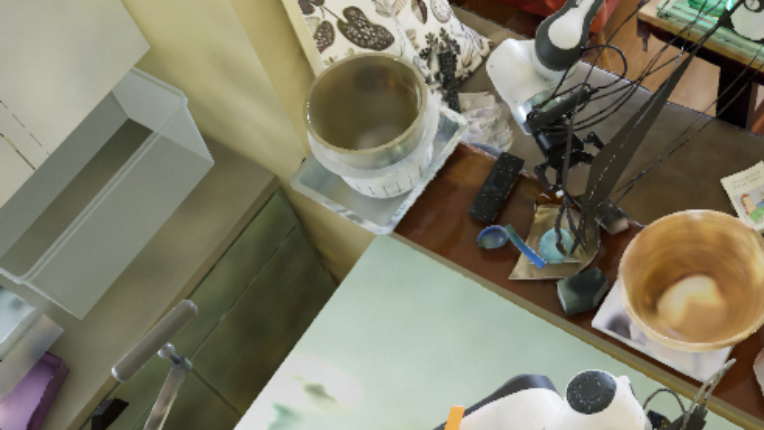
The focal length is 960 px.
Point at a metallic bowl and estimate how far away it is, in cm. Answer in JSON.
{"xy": [351, 107], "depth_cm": 198.6}
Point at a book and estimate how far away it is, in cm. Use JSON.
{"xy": [741, 188], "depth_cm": 263.5}
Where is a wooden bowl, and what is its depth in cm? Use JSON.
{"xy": [711, 297], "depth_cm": 181.9}
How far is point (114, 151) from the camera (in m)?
2.384
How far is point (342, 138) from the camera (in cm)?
198.9
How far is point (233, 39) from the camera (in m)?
1.797
